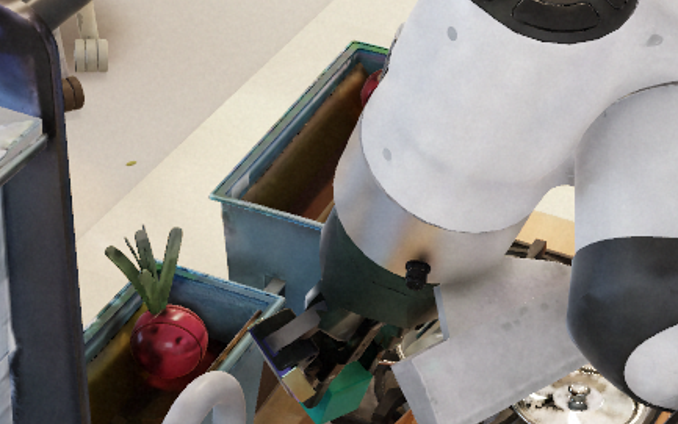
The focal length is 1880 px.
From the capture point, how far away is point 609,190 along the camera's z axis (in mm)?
748

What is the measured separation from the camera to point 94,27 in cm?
292.4

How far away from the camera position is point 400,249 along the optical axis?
0.826 metres

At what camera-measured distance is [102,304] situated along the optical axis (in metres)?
2.455

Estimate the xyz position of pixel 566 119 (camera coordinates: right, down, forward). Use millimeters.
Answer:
(90, -37, 744)

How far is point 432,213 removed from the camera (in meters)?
0.799

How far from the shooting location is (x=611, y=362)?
0.735 m

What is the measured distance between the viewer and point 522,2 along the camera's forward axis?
0.713 m

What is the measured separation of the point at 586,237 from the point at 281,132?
693 millimetres

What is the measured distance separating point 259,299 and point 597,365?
1.702ft

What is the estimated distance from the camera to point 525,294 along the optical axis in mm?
850

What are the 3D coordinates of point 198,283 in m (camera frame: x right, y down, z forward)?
(-0.094, 0.048, 1.259)

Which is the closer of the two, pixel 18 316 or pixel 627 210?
pixel 627 210

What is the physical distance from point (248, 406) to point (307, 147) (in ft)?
0.860

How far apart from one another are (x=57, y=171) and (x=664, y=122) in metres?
0.278

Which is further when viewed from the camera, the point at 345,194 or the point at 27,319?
the point at 27,319

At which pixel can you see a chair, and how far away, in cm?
(88, 41), 292.3 cm

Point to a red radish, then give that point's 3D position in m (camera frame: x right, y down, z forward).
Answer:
(160, 329), at (-0.114, 0.075, 1.208)

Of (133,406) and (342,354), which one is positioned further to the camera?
(133,406)
